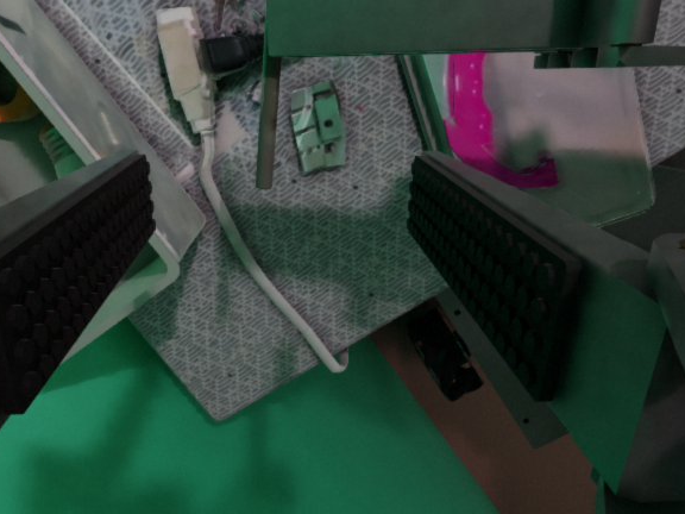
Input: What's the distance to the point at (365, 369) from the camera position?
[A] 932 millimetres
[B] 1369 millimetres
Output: A
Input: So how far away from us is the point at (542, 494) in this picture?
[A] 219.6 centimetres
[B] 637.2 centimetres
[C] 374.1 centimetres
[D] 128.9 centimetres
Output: D
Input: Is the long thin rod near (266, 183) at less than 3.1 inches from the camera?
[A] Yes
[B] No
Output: B
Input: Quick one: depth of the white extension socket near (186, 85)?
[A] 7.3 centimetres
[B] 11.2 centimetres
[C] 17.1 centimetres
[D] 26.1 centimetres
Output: D
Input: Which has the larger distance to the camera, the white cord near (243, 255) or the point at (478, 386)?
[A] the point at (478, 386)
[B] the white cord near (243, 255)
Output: A
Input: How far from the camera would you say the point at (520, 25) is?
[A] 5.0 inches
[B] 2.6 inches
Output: A
